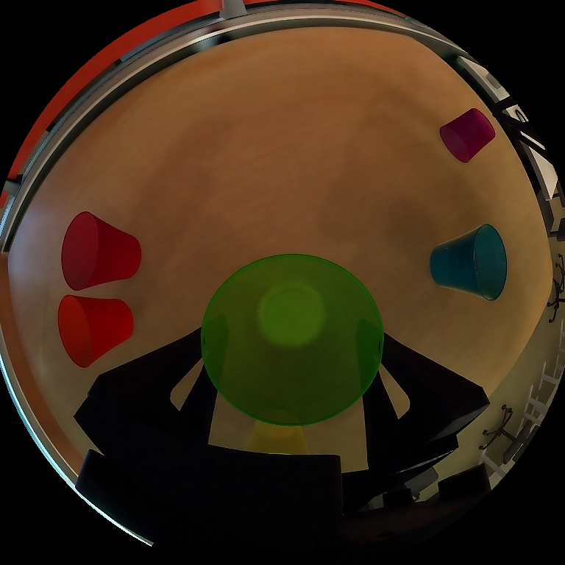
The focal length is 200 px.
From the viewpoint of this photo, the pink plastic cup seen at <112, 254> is 14.4 cm away.
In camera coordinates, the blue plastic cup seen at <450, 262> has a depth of 16.0 cm.
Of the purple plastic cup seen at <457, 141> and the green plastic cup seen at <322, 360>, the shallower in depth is the green plastic cup.
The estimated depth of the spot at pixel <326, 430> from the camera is 21.0 cm.
